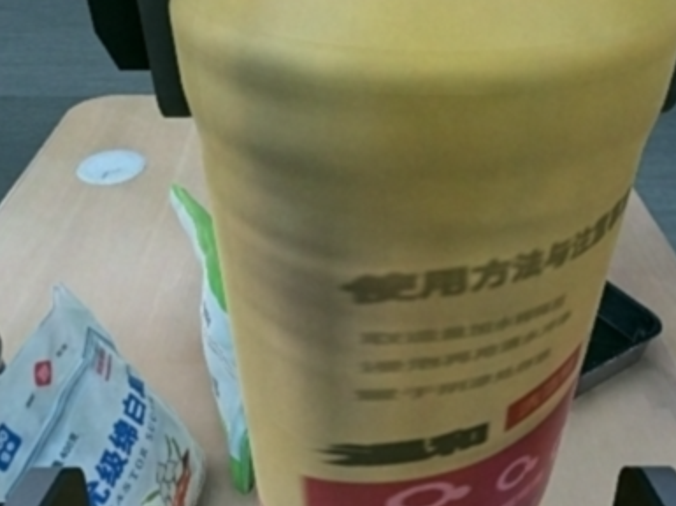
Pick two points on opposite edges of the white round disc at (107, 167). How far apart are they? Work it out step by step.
Real span: about 7.5 cm
Endpoints: (77, 171), (145, 163)
Span in the image = sqrt((145 - 77)^2 + (171 - 163)^2) = 68 px
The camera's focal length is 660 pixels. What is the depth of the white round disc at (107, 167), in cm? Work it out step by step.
Depth = focal length * real span / span in the image = 660 * 7.5 / 68 = 72.8 cm
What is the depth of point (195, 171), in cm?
76.4
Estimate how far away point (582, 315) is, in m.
0.09
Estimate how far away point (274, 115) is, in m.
0.06
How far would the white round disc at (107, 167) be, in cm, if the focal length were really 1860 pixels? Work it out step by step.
Depth = focal length * real span / span in the image = 1860 * 7.5 / 68 = 205.1 cm
